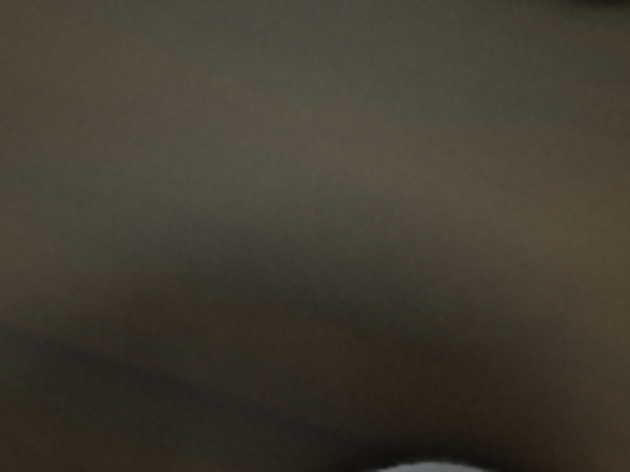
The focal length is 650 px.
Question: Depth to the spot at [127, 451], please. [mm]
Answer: approximately 117 mm

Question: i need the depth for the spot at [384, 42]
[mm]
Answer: approximately 123 mm

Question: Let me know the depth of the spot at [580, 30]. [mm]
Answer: approximately 118 mm

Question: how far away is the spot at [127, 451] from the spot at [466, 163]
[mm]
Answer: approximately 80 mm

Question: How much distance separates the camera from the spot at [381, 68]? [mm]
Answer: approximately 122 mm

